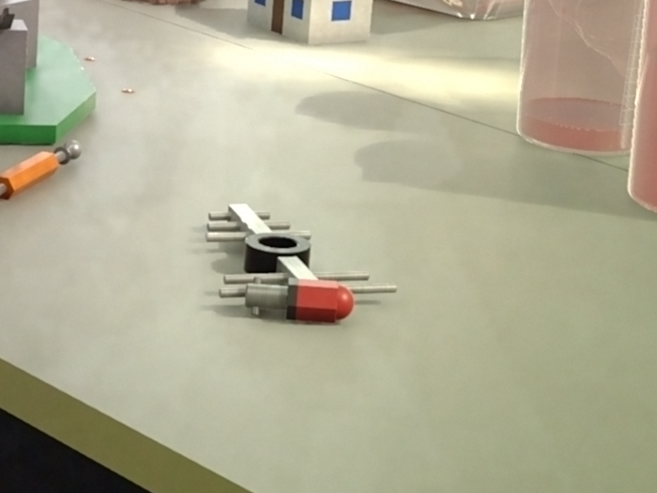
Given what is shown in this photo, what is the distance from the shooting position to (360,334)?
0.826m

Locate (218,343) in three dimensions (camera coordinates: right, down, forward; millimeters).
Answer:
(-39, 35, 806)

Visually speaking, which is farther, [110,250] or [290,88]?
[290,88]

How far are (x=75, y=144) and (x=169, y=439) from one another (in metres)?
0.321

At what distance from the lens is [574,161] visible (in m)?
1.090

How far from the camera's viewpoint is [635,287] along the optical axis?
35.67 inches

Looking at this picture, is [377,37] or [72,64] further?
[377,37]

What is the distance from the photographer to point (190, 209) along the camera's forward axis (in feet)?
3.152

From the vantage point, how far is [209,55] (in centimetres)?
124.6

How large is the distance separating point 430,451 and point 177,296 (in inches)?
6.37

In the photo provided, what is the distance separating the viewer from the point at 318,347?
80.9cm

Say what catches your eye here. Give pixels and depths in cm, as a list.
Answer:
- orange handled metal rod (25, 175): 96.1 cm
- aerial (267, 263): 87.4 cm

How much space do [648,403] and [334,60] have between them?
51.4 cm

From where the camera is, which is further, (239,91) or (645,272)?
(239,91)

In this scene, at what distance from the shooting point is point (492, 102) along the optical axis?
1.192 metres

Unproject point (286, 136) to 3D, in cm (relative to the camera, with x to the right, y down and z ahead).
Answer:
(-2.0, -5.3, 109.1)

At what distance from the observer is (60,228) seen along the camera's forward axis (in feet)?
3.021

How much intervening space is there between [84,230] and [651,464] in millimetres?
290
